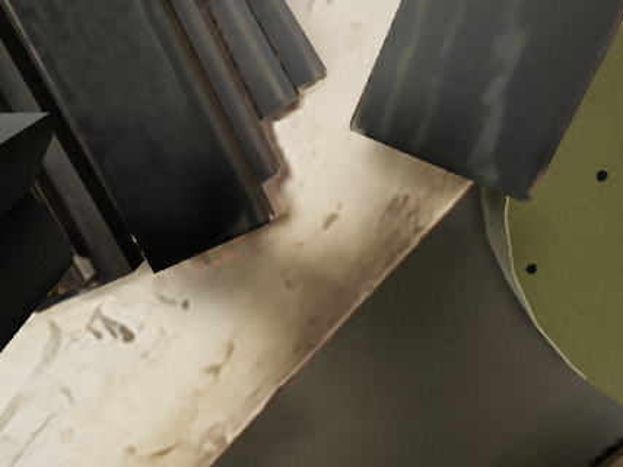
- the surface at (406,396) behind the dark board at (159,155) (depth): 1031 mm
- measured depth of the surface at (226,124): 253 mm
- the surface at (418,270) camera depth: 1216 mm
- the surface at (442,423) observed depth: 1292 mm
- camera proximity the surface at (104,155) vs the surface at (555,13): The surface at (555,13)
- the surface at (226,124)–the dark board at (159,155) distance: 26 mm
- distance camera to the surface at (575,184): 805 mm
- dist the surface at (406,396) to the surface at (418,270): 238 mm
